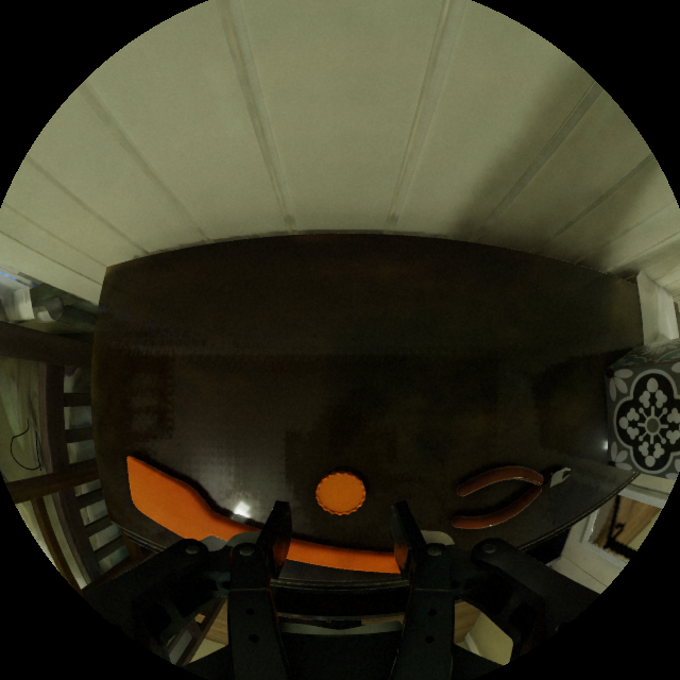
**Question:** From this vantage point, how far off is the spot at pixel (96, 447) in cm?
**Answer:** Roughly 14.5 cm.

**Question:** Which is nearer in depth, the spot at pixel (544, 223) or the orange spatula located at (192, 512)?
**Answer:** That would be the orange spatula located at (192, 512).

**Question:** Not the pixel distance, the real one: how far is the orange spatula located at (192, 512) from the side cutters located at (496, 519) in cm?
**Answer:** roughly 22.6 cm

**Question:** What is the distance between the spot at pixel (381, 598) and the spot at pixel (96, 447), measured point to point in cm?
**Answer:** Close to 72.3 cm.

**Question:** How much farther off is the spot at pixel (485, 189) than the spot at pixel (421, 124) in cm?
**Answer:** The gap is 4.1 cm.

